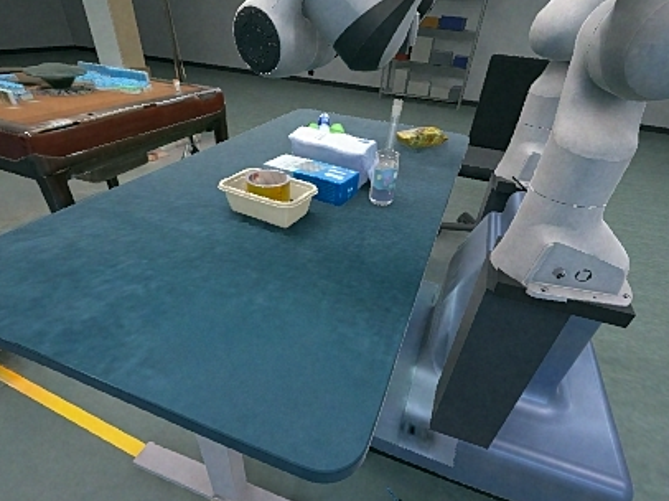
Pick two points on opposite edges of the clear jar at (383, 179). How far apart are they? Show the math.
Actual span: about 10.4 cm
Edges: (379, 204), (387, 156)
Span in pixels = sqrt((387 - 379)^2 + (204 - 156)^2) = 49 px
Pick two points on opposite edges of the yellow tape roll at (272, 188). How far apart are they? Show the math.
Actual span: about 8.6 cm
Edges: (245, 186), (289, 186)
Span in pixels = 289 - 245 = 44 px
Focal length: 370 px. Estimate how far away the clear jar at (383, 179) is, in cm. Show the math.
Distance from the camera = focal length * actual span / span in pixels = 370 * 10.4 / 49 = 78.5 cm
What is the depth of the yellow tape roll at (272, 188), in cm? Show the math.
Distance from the camera = focal length * actual span / span in pixels = 370 * 8.6 / 44 = 72.3 cm
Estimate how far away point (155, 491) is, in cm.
103.6
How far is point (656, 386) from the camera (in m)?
1.476
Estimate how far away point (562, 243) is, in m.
0.553
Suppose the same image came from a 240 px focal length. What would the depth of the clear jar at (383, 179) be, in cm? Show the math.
Distance from the camera = focal length * actual span / span in pixels = 240 * 10.4 / 49 = 50.9 cm
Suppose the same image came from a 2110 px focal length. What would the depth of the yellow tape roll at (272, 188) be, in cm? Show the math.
Distance from the camera = focal length * actual span / span in pixels = 2110 * 8.6 / 44 = 412.4 cm
